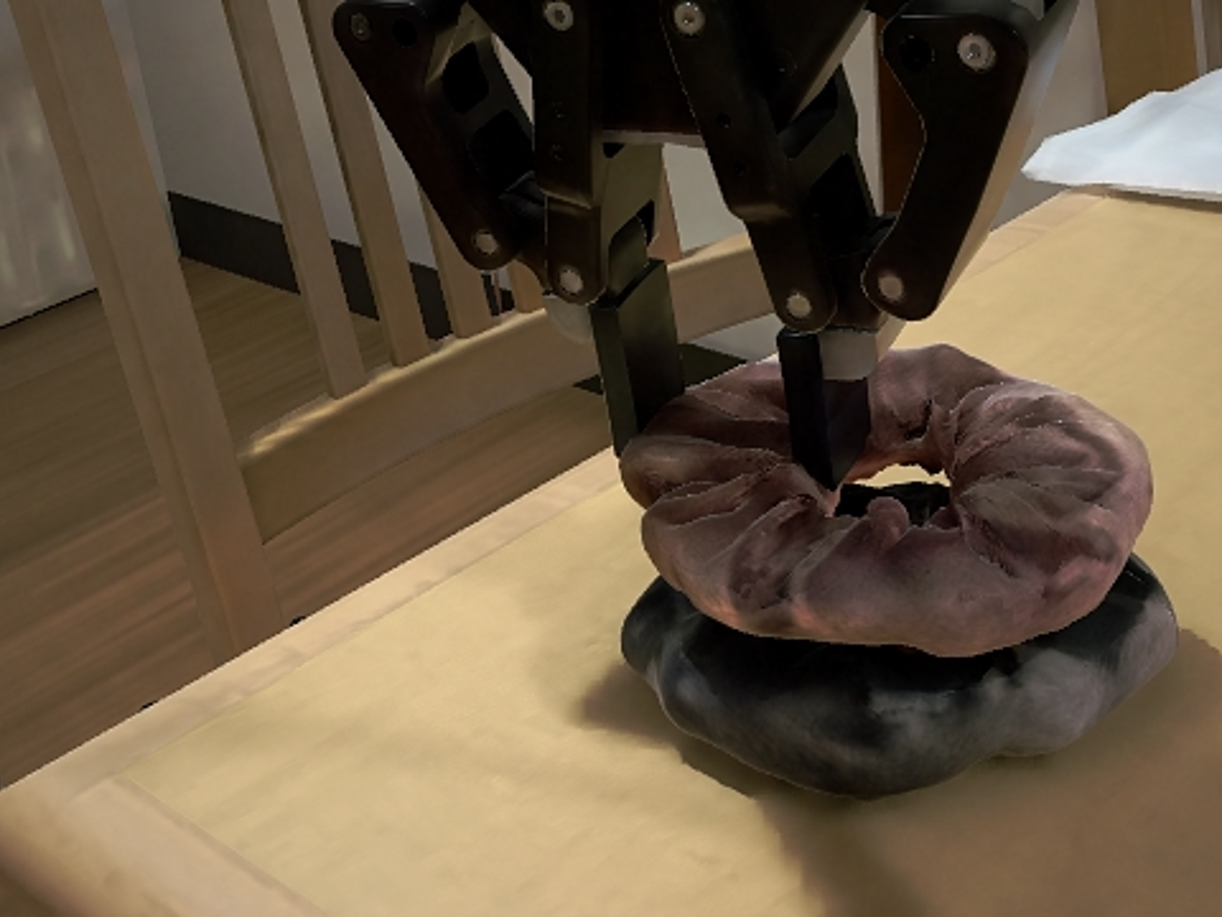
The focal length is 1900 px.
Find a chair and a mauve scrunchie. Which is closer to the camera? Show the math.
Chair: at (103, 187), depth ≈ 90.4 cm
Mauve scrunchie: at (1001, 561), depth ≈ 32.7 cm
Comparison: 32.7 < 90.4
Closer: mauve scrunchie
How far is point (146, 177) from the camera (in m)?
0.916
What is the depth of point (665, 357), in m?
0.390
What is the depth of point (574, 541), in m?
0.442
